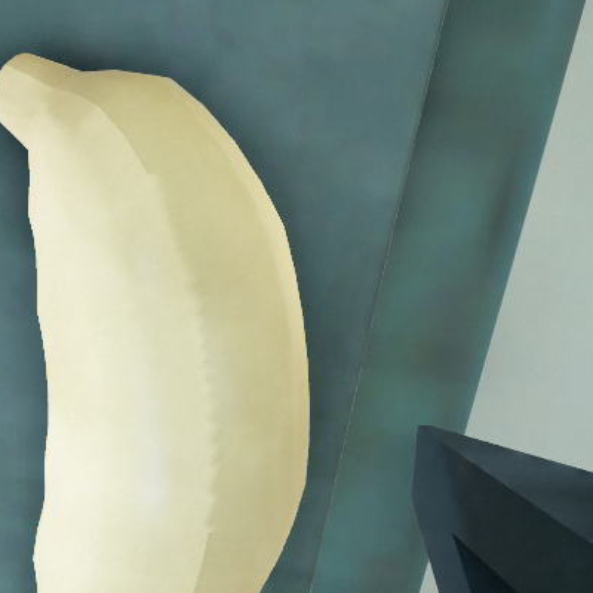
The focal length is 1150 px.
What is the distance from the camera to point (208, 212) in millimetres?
144

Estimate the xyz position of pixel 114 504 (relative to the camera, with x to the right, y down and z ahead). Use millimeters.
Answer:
(-24, 27, 148)

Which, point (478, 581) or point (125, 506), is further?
point (125, 506)

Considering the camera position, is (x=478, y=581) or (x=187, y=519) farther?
(x=187, y=519)

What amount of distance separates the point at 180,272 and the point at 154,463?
0.97 inches

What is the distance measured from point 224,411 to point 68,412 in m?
0.021

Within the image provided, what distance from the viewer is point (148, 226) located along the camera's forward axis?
142 mm

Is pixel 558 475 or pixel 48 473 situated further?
pixel 48 473

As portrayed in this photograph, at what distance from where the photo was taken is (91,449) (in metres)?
0.148

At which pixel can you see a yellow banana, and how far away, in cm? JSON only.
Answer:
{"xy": [214, 430], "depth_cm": 14.4}

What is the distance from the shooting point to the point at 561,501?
4.29 inches

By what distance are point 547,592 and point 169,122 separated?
0.075 meters

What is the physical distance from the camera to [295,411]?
0.501ft

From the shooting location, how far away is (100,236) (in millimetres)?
143

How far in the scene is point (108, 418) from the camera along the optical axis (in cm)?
14.5

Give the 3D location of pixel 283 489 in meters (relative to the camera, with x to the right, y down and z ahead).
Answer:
(-0.002, 0.026, 0.154)

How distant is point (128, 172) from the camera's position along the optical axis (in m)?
0.144

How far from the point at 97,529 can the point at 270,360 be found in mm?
33
